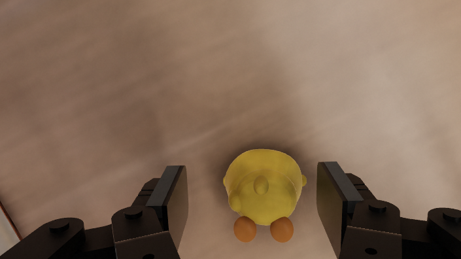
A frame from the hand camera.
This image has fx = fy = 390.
What's the approach-axis offset to pixel column 297, row 168 from the fingertips?
Answer: 17 mm
Which way must you shift to be aligned with pixel column 297, row 168: left or right?
Answer: right
Left or right: where is pixel column 34, row 16 relative to the jaws?
Answer: left
Would the hand remain short of pixel column 34, row 16 following a 90 mm forward move along its axis?
Answer: no
